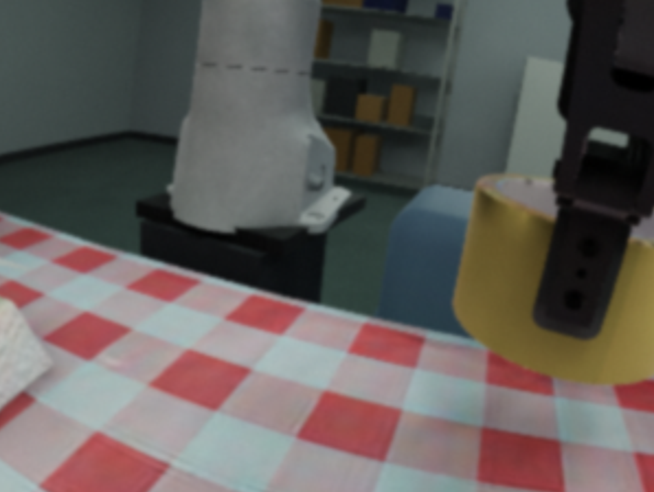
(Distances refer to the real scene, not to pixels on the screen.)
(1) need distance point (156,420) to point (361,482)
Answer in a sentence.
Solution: The straight-line distance between point (156,420) and point (361,482) is 3.8 inches.
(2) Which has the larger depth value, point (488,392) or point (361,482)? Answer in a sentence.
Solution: Checking point (488,392) against point (361,482), the farther from the camera turns out to be point (488,392).
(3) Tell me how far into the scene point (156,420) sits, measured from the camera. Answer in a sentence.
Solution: The depth of point (156,420) is 8.4 inches.
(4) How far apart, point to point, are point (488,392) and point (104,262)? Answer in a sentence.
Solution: distance from point (488,392) to point (104,262) is roughly 11.4 inches
